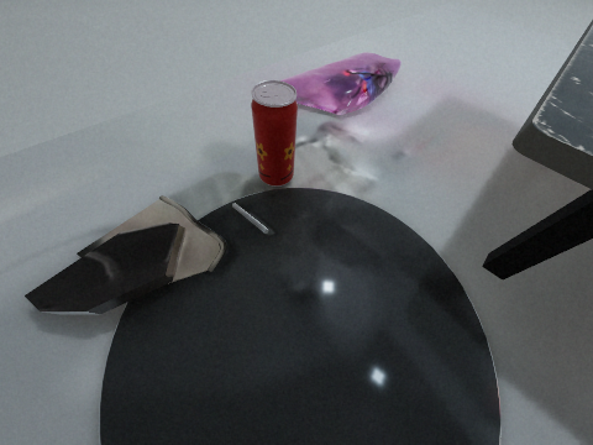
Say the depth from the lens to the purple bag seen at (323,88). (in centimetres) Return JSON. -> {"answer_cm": 50.2}
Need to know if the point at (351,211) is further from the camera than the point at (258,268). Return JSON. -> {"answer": true}
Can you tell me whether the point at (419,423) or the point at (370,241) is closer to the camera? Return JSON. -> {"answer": "point at (419,423)"}
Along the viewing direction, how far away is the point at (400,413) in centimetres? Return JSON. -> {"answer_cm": 21.2}
